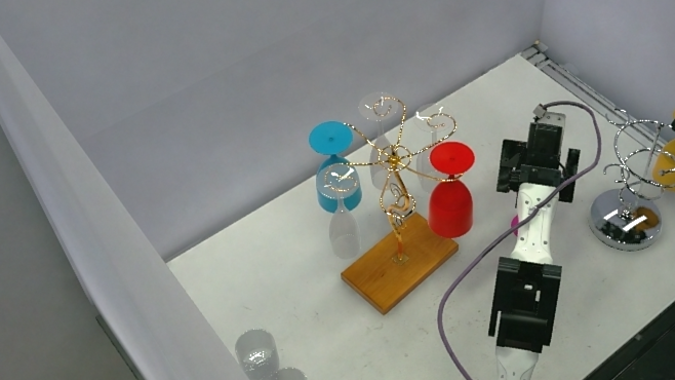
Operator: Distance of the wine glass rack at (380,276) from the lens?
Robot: Roughly 1.67 m.
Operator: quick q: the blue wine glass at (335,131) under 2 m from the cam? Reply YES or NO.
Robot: YES
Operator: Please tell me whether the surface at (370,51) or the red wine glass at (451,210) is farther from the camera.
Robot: I'd go with the surface at (370,51).
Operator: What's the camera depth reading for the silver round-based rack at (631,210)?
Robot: The silver round-based rack at (631,210) sits about 1.69 m away.
